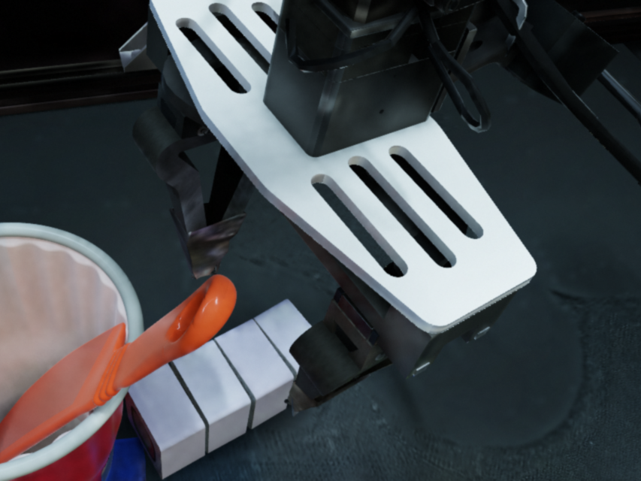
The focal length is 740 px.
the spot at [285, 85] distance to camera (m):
0.208
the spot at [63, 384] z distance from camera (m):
0.289
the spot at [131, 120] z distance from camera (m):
0.483
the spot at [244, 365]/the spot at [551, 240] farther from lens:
spot at [551, 240]
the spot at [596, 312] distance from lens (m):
0.441
